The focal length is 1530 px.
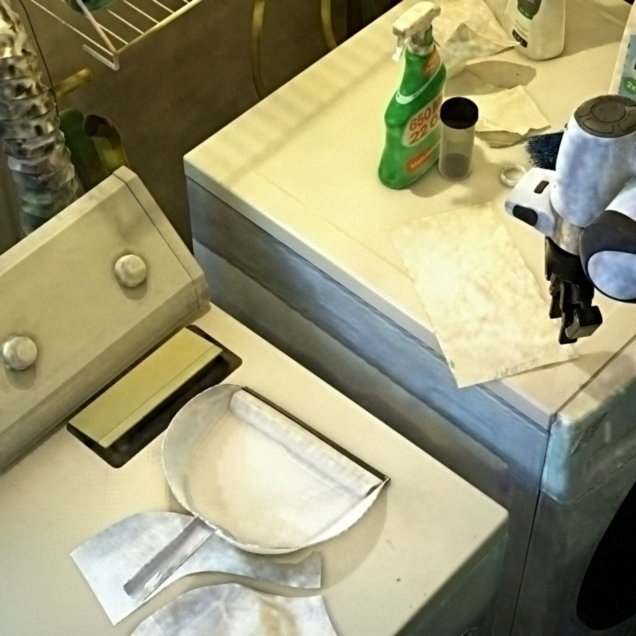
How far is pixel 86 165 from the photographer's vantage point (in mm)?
2286

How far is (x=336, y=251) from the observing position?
197.8 cm

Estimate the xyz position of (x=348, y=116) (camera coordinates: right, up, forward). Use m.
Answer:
(0.042, 0.282, 2.143)

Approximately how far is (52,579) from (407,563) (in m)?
0.41

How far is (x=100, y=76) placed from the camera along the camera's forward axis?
2355 millimetres

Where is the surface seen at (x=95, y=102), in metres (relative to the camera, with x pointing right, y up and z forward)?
(-0.345, 0.334, 2.379)

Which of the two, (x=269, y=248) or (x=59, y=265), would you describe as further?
(x=269, y=248)

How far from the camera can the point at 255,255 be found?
210.7cm

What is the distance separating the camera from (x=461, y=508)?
183.3cm

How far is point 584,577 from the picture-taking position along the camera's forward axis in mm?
2107

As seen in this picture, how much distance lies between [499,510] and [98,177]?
0.86 meters

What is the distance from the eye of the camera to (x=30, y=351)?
1.85 meters

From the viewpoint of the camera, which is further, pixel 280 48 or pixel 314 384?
pixel 280 48

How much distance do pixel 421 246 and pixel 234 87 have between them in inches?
30.45

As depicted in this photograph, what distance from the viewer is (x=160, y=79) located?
97.29 inches

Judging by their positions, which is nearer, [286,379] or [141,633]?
[141,633]

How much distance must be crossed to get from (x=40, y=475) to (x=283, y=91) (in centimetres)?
66.1
